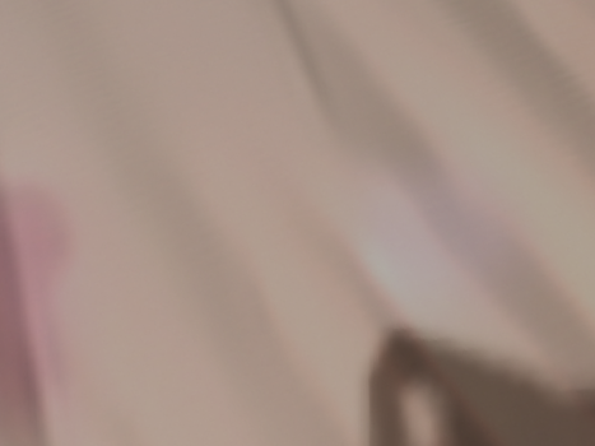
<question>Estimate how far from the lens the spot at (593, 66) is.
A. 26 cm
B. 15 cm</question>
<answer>A</answer>
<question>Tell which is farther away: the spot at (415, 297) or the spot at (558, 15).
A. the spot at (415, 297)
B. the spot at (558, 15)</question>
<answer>B</answer>
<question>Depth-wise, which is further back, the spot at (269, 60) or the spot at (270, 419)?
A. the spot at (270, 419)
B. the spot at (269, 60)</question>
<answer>B</answer>
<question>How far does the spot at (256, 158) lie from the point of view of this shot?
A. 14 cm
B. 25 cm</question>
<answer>B</answer>
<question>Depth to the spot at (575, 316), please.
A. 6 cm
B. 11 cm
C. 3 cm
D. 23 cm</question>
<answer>D</answer>
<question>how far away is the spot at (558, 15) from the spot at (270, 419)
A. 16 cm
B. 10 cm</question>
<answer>A</answer>
